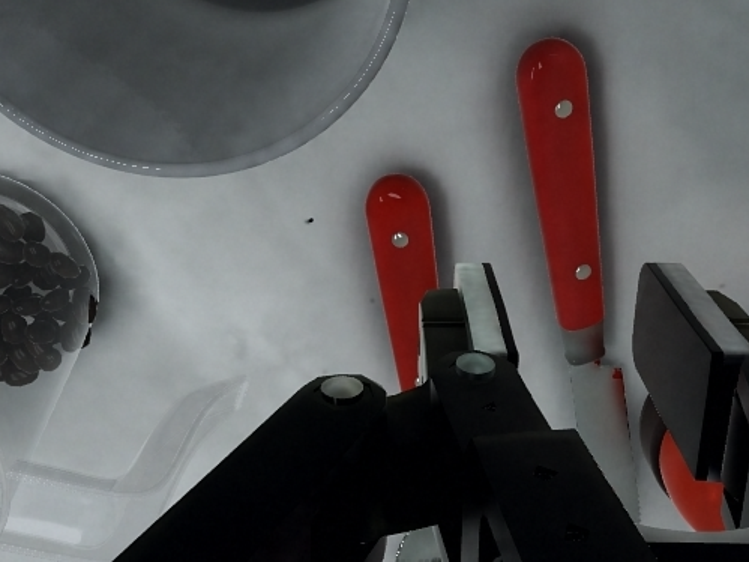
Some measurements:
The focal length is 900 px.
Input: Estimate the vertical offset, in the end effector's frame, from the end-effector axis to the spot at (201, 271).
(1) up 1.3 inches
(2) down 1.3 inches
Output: (2) down 1.3 inches
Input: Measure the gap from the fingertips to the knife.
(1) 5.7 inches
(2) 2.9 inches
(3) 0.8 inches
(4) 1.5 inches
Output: (2) 2.9 inches
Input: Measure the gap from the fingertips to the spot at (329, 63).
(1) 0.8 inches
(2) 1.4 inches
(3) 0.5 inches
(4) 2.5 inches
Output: (4) 2.5 inches
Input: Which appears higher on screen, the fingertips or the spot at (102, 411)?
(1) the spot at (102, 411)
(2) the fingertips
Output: (2) the fingertips
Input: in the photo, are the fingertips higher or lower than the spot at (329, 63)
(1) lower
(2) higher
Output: (1) lower
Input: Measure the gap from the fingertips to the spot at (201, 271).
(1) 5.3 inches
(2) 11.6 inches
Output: (1) 5.3 inches
